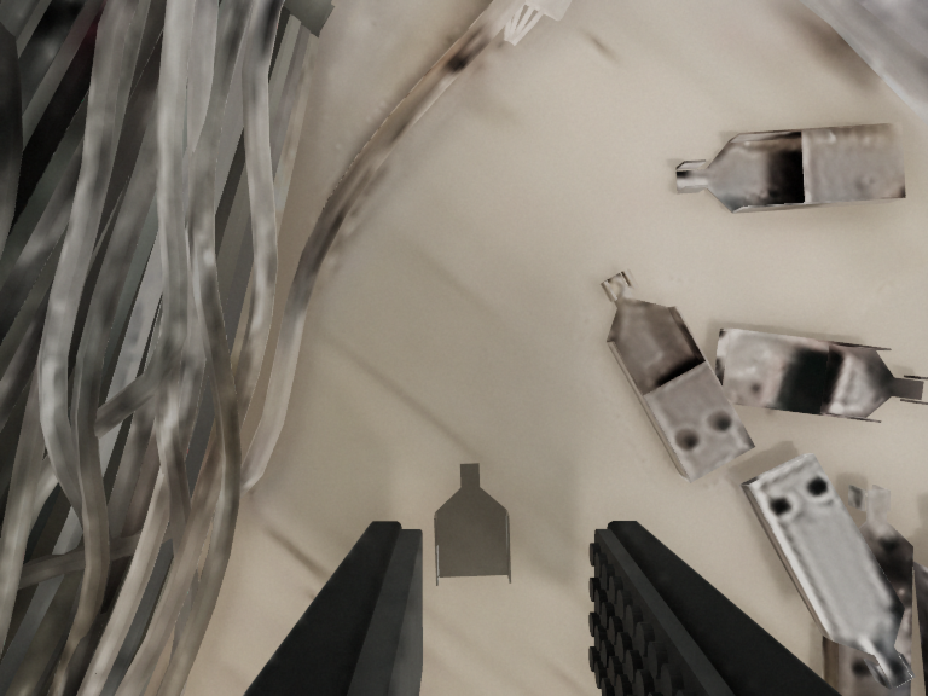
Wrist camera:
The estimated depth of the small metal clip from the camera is 4 inches.
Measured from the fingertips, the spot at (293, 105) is 3 inches away.
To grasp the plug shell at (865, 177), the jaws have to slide right.
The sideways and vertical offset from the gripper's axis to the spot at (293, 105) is 1 inch left and 3 inches up.
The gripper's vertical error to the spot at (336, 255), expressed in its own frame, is 2 inches up.
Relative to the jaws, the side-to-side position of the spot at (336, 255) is 1 inch to the left.
